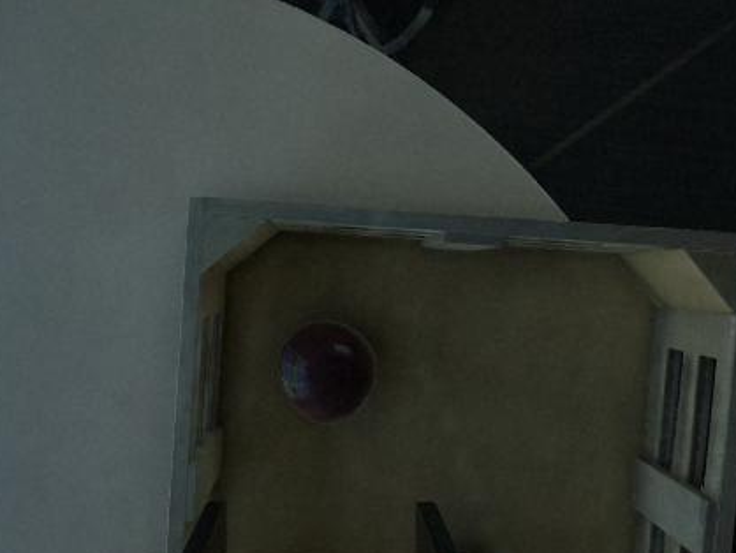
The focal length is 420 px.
[request] Can the hand, opened 2.6 cm, get around the dark purple plum at x=312, y=358? (yes/no)
[reply] No
[request] depth from camera for the dark purple plum at x=312, y=358
[reply] About 21.1 cm
